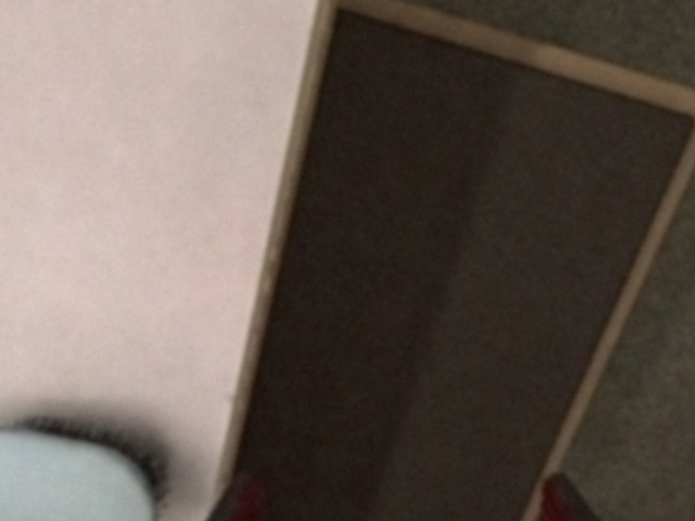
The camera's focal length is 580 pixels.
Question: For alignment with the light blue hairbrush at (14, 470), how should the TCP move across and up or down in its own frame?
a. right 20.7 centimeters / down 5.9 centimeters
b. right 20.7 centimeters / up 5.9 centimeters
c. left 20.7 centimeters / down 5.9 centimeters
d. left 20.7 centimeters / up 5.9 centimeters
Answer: c.

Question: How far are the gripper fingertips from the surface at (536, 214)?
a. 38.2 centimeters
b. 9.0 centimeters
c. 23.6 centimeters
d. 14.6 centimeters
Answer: a.

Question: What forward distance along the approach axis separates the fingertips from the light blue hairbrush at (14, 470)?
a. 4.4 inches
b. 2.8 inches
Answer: a.

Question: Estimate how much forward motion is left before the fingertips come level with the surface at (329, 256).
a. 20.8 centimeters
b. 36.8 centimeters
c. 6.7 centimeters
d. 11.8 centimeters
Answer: b.

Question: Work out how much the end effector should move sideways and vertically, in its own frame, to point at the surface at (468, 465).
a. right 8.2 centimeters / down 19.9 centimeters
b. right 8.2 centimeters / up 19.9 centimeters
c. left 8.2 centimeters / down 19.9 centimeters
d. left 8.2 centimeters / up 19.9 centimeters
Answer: a.

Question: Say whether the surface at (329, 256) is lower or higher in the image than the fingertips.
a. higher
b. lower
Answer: a.

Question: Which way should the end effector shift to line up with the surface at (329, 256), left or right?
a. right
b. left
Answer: b.

